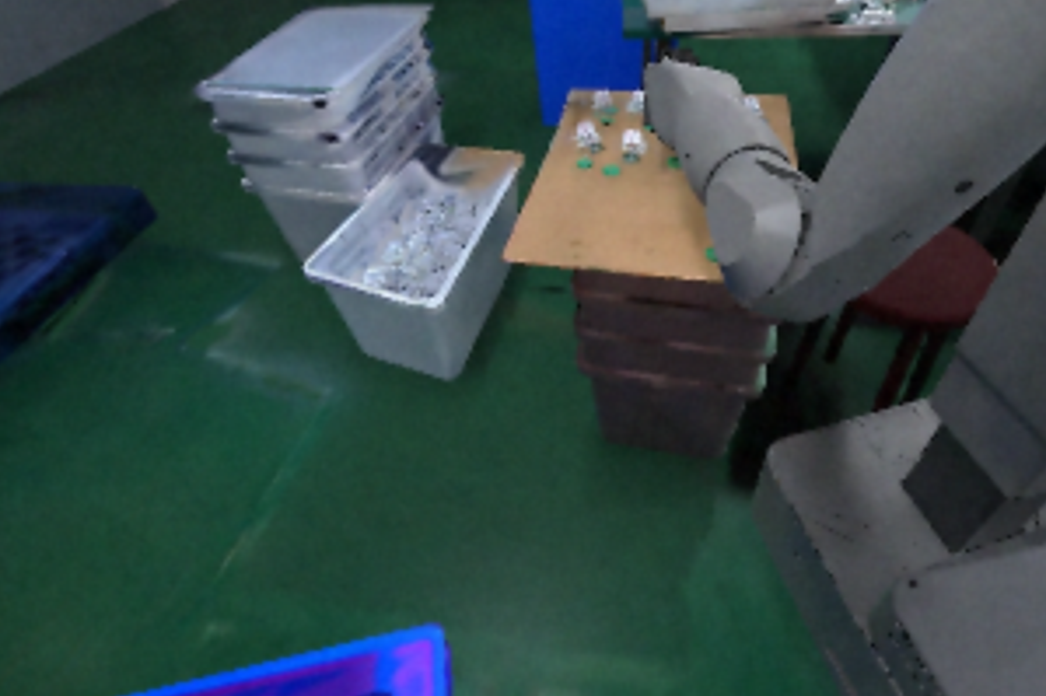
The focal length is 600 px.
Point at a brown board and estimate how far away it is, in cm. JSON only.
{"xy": [596, 222], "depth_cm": 96.2}
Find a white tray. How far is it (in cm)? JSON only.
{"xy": [820, 15], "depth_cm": 115.5}
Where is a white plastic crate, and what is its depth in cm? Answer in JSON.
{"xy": [316, 134], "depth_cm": 143.4}
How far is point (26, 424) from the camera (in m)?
1.445
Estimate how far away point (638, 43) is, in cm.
217.3
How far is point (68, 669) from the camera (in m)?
1.057
